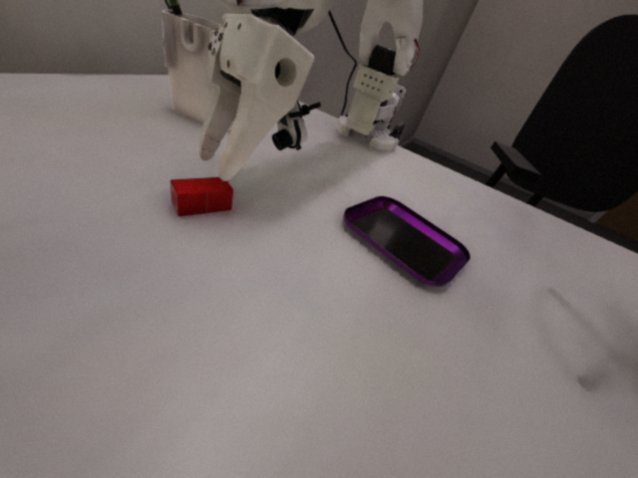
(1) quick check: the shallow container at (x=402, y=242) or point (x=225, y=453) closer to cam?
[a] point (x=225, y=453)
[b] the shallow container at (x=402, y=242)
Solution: a
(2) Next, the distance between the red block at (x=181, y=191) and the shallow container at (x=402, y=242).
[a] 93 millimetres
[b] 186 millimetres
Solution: b
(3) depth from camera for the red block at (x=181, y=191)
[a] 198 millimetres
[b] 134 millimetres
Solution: a
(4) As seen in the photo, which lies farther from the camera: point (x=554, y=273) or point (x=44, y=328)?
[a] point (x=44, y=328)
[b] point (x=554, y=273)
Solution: b
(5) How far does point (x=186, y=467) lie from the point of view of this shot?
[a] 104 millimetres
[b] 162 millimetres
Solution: a
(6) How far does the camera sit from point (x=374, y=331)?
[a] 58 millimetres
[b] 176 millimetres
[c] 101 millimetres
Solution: b
